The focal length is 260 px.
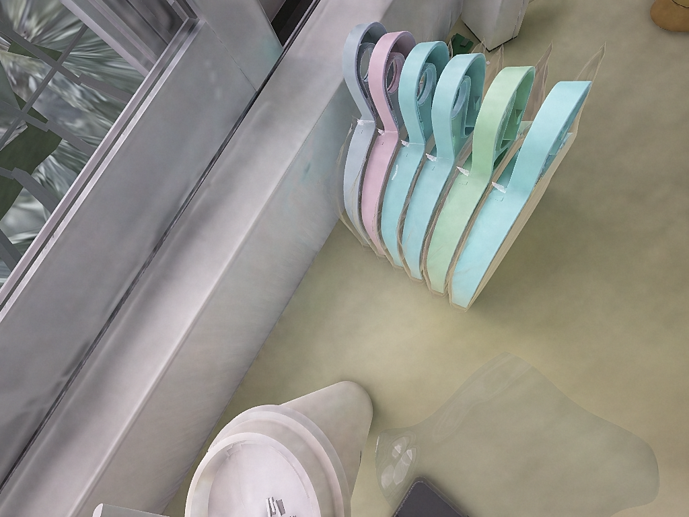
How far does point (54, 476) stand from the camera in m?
0.222

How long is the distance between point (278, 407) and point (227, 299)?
0.405ft

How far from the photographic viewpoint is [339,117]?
0.257 metres

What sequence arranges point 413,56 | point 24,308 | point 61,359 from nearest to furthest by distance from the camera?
1. point 413,56
2. point 24,308
3. point 61,359

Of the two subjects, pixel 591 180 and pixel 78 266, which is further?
pixel 591 180

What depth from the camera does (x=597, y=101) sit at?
0.978 ft

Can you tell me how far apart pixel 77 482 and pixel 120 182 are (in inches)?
9.71

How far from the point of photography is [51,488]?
219 mm

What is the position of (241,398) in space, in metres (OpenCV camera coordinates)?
(-0.133, 0.181, 0.336)

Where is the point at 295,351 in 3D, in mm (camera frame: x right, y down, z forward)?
(-63, 118, 331)

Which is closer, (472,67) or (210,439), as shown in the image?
(472,67)

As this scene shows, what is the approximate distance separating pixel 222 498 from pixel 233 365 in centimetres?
17.7

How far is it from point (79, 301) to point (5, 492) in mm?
193

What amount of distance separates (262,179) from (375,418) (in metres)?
0.275

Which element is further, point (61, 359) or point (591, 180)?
point (591, 180)

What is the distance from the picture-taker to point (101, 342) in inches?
9.61

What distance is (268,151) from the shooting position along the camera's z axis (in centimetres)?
24.1

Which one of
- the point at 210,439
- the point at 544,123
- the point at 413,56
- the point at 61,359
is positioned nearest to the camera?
the point at 544,123

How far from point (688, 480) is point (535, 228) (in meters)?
0.237

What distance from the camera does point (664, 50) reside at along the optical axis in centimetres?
29.1

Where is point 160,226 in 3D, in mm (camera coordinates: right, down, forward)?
(-173, -30, 245)

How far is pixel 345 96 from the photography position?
25.0cm

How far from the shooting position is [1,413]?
208mm
